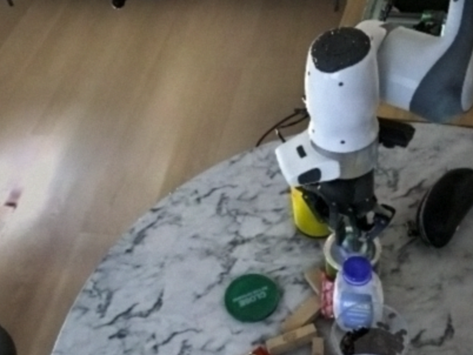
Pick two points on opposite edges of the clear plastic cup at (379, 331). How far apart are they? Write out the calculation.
True span ≈ 9.9 cm
Endpoints: (331, 327), (410, 335)
Span in the image = √((410 − 331)² + (335 − 327)²) = 79 px
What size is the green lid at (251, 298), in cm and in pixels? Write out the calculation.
True span ≈ 8.5 cm
Endpoints: (224, 298), (278, 298)
Span in the image = 278 − 224 = 54 px
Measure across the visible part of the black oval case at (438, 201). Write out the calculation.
True span ≈ 7.0 cm
Endpoints: (425, 192), (463, 218)
Span in the image = √((463 − 425)² + (218 − 192)²) = 46 px
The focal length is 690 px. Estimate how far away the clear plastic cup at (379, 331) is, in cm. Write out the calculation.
Depth = focal length × true span ÷ span in the image = 690 × 9.9 ÷ 79 = 86.5 cm
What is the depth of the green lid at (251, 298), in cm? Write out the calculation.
Depth = focal length × true span ÷ span in the image = 690 × 8.5 ÷ 54 = 108.6 cm
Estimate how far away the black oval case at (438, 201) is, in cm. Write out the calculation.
Depth = focal length × true span ÷ span in the image = 690 × 7.0 ÷ 46 = 105.0 cm
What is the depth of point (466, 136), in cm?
125.3
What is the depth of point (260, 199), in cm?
122.2
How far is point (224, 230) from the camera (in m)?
1.184
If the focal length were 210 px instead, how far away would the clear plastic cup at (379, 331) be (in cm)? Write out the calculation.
Depth = focal length × true span ÷ span in the image = 210 × 9.9 ÷ 79 = 26.3 cm
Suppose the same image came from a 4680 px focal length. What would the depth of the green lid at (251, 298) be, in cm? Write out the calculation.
Depth = focal length × true span ÷ span in the image = 4680 × 8.5 ÷ 54 = 736.7 cm
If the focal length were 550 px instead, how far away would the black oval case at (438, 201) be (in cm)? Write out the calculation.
Depth = focal length × true span ÷ span in the image = 550 × 7.0 ÷ 46 = 83.7 cm
